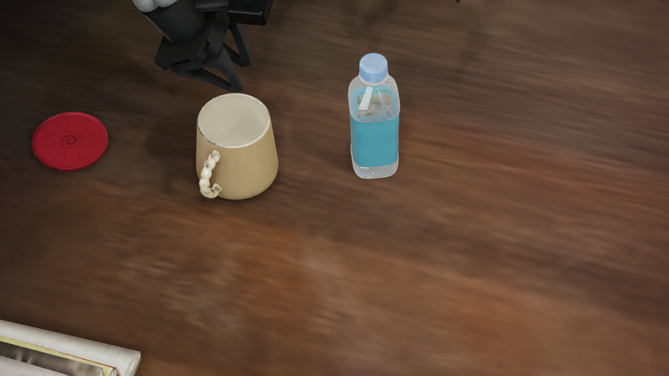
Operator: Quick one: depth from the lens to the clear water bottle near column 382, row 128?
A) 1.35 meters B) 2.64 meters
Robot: B) 2.64 meters
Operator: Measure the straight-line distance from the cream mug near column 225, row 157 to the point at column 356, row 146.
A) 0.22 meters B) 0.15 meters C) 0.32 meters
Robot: B) 0.15 meters
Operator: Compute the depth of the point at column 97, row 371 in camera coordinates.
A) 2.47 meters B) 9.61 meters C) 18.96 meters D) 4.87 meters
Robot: A) 2.47 meters
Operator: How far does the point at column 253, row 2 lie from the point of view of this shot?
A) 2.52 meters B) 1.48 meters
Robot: A) 2.52 meters
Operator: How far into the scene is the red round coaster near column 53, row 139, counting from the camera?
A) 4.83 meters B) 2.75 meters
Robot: B) 2.75 meters
